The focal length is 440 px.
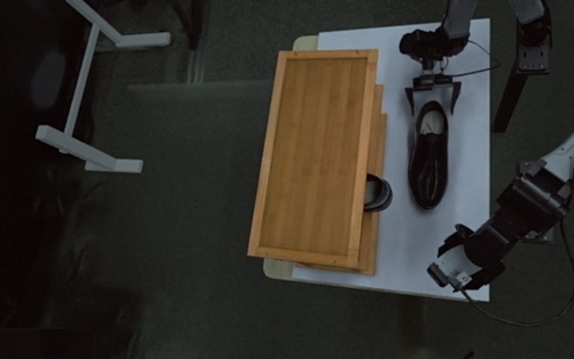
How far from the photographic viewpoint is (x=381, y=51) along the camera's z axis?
1.365m

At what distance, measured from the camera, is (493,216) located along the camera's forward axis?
73.9 cm

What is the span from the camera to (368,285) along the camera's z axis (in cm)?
118.6

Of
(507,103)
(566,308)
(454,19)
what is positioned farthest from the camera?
(507,103)

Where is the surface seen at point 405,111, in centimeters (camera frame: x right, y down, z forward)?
(34.4, -19.9, 129.0)

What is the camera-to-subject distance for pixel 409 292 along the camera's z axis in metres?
1.151

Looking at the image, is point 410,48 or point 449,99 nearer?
point 410,48

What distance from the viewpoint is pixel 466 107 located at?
1.239 m

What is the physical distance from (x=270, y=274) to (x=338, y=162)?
519 mm

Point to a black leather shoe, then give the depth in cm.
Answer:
(427, 173), 116.5 cm

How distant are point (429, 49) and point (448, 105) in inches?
7.10

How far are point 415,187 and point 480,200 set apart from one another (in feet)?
0.548

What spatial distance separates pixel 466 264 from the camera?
2.481ft

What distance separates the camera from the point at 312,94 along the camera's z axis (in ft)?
3.167

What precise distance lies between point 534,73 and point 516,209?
66.4cm

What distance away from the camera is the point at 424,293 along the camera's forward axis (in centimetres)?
113.9

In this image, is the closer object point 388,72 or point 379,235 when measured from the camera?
point 379,235

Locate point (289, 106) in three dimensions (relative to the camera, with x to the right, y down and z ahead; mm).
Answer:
(6, -160, 972)
